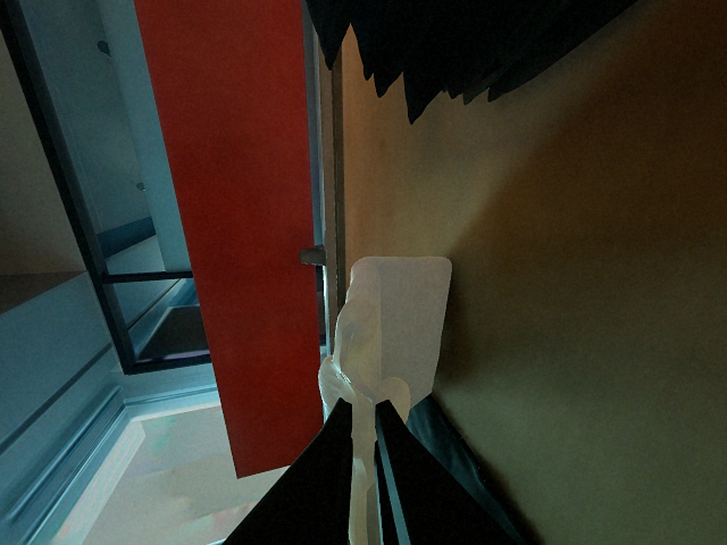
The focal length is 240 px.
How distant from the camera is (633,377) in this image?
3.54 inches

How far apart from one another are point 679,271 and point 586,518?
0.117 meters

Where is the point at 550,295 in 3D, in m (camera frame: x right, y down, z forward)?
(0.092, 0.011, 0.118)

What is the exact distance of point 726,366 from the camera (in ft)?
0.229

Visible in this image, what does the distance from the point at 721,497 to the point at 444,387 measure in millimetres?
152

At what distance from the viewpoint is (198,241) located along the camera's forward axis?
0.583 m

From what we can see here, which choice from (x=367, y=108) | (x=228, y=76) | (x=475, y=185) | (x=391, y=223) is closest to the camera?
(x=475, y=185)

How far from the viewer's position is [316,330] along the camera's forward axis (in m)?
0.736

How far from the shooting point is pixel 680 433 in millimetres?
79

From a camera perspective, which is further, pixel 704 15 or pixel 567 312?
pixel 567 312

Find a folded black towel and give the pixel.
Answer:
(520, 39)

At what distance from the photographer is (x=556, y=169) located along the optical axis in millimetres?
111

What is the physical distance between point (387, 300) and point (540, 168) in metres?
0.107

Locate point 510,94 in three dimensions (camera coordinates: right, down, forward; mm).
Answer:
(80, -97, 130)

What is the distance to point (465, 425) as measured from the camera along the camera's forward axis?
0.626 ft

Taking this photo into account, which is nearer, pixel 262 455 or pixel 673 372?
pixel 673 372

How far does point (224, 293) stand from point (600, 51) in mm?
726

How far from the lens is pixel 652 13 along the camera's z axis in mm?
78
